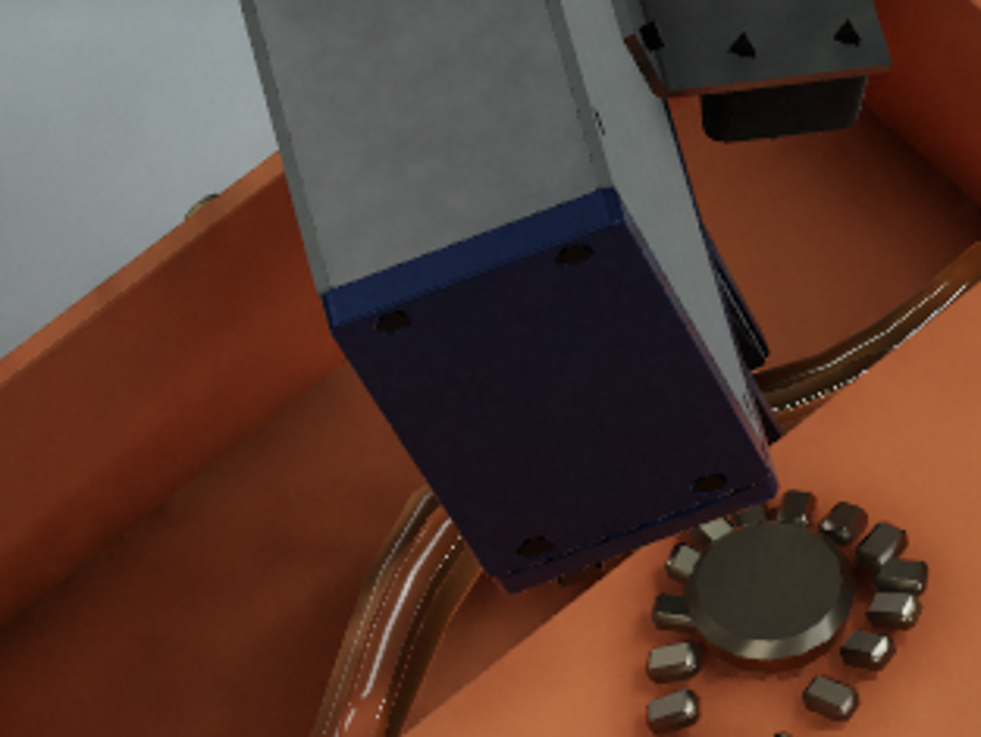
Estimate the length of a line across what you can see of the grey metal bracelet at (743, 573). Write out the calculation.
True span: about 2.9 cm
Endpoints: (669, 555), (852, 600)
Span in pixels = sqrt((852 - 669)^2 + (600 - 555)^2) = 188 px
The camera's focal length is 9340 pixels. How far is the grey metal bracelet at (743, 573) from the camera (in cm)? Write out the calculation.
Depth = focal length * true span / span in pixels = 9340 * 2.9 / 188 = 144.1 cm
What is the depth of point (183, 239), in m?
1.454
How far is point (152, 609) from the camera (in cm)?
149.5
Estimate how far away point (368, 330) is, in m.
1.283
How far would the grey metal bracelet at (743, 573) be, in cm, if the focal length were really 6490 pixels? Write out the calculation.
Depth = focal length * true span / span in pixels = 6490 * 2.9 / 188 = 100.1 cm
